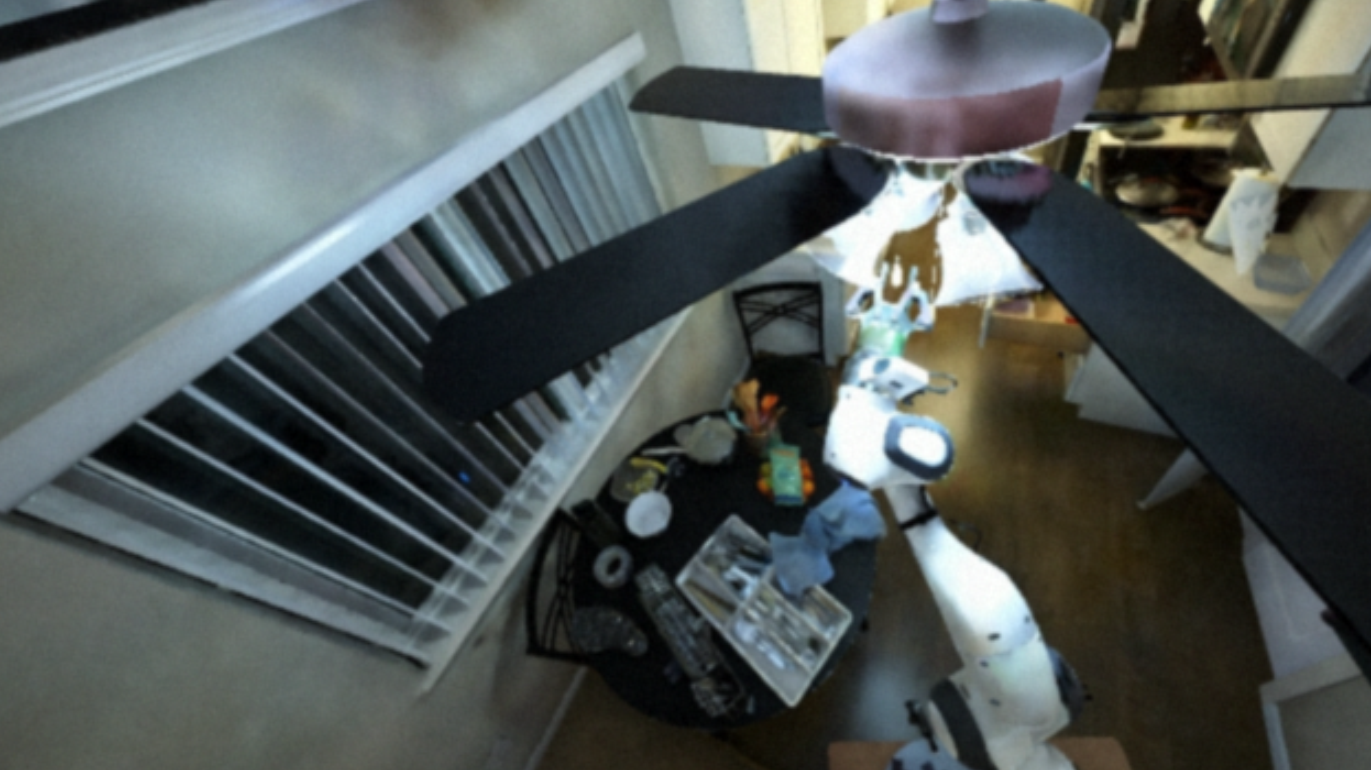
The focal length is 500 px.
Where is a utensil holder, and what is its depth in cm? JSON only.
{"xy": [762, 427], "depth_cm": 192.3}
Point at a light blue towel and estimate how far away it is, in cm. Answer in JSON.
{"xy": [802, 562], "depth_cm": 156.6}
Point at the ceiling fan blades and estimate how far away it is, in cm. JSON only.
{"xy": [1268, 425], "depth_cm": 29.7}
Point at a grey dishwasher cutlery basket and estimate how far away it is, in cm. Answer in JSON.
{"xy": [659, 612], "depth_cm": 149.2}
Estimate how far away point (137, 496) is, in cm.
95.7
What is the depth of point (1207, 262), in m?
2.011
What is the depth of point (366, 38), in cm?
106.5
